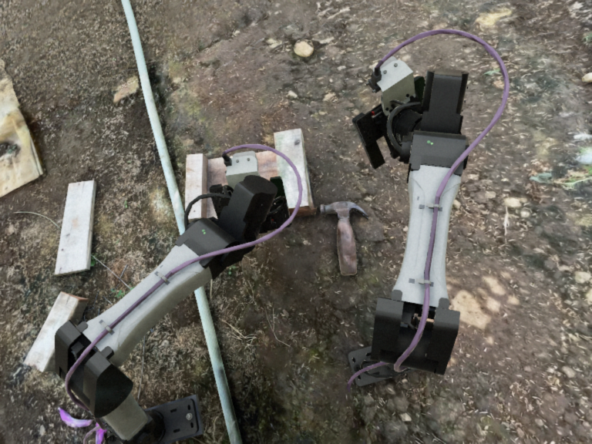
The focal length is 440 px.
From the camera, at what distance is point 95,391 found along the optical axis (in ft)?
1.866

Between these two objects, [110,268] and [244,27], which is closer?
[110,268]

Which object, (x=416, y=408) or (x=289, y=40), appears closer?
(x=416, y=408)

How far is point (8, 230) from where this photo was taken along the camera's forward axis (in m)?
1.235

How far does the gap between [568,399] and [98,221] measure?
116.1cm

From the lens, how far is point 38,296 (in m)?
1.148

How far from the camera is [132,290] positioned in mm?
619

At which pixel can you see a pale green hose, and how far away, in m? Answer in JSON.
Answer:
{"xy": [166, 163], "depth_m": 1.165}

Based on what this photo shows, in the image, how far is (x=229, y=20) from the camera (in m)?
1.307

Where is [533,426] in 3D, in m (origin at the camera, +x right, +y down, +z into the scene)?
(0.456, 0.393, 0.850)

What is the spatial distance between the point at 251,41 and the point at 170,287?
0.911m

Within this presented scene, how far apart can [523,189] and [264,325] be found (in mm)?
668

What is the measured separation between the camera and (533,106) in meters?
1.079

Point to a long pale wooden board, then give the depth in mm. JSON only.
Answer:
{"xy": [76, 256], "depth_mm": 1140}

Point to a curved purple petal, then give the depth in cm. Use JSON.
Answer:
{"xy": [72, 422], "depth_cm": 102.2}

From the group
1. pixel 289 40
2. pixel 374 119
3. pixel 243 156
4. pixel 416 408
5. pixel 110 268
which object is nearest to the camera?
pixel 374 119

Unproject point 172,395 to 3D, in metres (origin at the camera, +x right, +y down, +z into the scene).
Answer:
(-0.280, 0.394, 1.003)

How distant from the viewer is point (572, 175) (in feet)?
3.308

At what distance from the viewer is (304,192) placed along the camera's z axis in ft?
3.184

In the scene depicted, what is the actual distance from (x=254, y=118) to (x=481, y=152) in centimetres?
57.1
